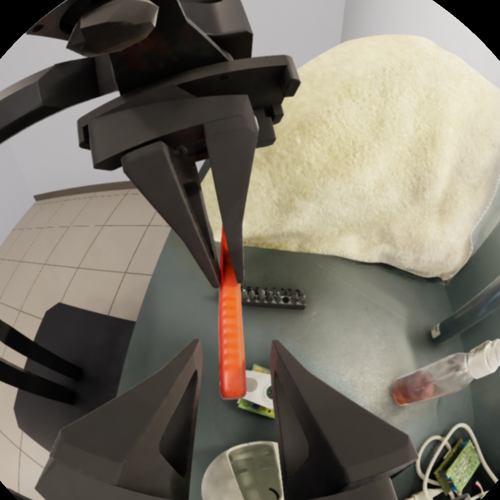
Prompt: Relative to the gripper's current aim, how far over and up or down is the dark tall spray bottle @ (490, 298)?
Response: It needs 22.9 centimeters to the right and 0.4 centimeters up.

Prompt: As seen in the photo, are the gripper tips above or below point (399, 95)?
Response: The gripper tips appear below point (399, 95) in the photo.

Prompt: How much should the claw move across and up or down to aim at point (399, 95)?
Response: 14.7 centimeters to the right and 17.0 centimeters up.

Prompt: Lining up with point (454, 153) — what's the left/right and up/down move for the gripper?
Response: 23.1 centimeters to the right and 13.1 centimeters up, then it's aligned.

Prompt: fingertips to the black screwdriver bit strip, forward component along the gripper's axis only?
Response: 10.9 centimeters in the pointing direction.

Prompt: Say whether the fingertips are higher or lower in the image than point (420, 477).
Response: The fingertips are higher in the image.

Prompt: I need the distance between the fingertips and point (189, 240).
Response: roughly 5.5 centimeters

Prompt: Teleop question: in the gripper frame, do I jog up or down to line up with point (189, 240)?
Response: To aim directly at point (189, 240), the end effector must shift, in its own frame, up.

